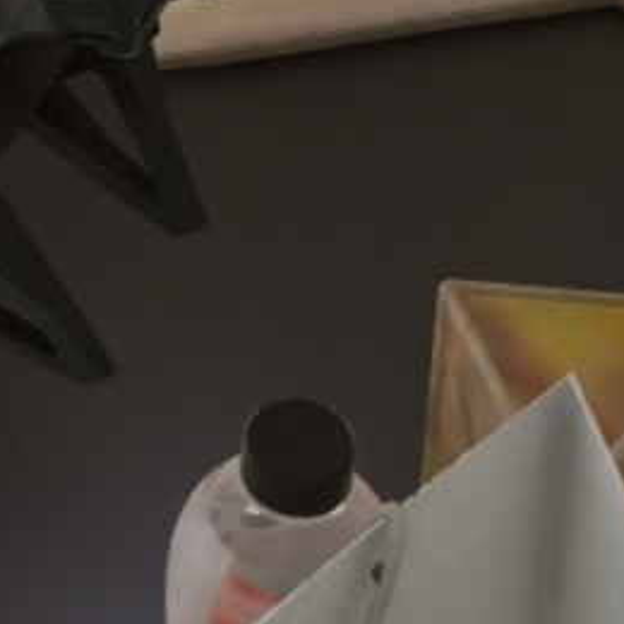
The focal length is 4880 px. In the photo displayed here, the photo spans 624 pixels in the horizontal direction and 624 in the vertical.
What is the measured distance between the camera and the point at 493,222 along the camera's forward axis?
1.672m

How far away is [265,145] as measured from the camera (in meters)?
1.686

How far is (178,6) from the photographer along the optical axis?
1.709m

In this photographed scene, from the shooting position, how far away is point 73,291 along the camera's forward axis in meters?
1.646

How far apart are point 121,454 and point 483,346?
26.3cm

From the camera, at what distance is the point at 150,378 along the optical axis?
5.337 feet

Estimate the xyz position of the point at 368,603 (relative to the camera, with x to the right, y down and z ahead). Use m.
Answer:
(0.014, 0.072, 1.201)

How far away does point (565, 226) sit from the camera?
1672 millimetres

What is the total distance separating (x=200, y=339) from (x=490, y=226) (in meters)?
0.111

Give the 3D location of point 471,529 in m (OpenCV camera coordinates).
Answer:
(0.040, 0.054, 1.220)

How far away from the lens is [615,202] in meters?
1.679

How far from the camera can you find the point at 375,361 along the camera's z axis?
1.636m

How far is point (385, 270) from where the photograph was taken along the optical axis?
5.438 feet

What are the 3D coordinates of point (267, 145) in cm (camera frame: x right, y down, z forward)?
(-1.5, -5.8, 168.6)
